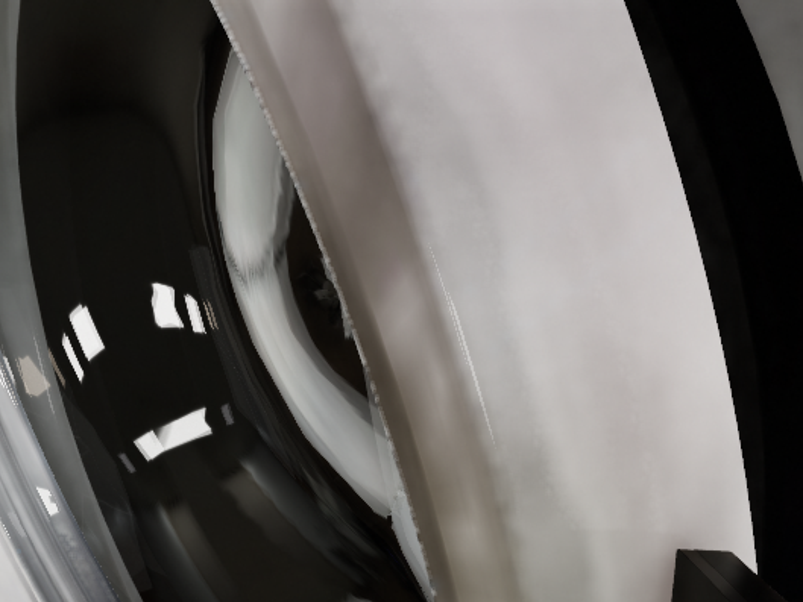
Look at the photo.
Is the arm lined up on the point at column 709, row 93, give or take 2 inches?
Answer:
No
What vertical offset, in the gripper frame, lies between the point at column 685, row 181 and the gripper's approach axis (inches)?
Answer:
Up: 2.3 inches
Estimate depth: the point at column 685, row 181. I need it in inches.
Answer:
7.9 inches
1 inch forward along the gripper axis — would that still leave it short of the point at column 709, row 93?
Answer:
Yes
You're trying to reach the point at column 685, row 181. Move left or right?
Answer:
Right
